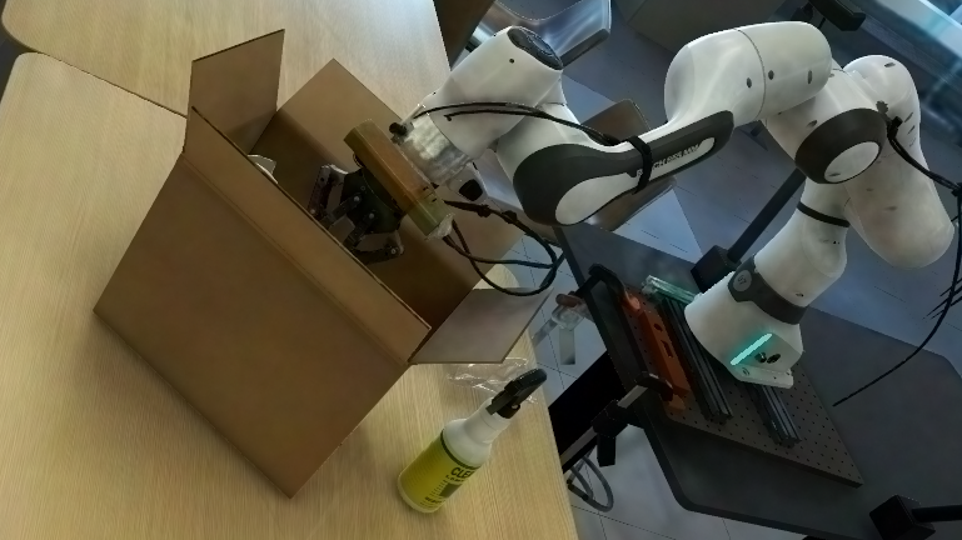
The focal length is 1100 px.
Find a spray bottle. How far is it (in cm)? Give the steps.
Pixel: (438, 481)
Opposite edges: (435, 436), (472, 473)
Apparent size = √((472 − 435)² + (473 − 436)²) = 52 px
Real size ≈ 6.4 cm
Depth = focal length × real size / apparent size = 1100 × 6.4 / 52 = 135.4 cm
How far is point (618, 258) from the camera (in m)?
1.927
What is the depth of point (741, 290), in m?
1.706
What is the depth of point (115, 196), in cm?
150.0
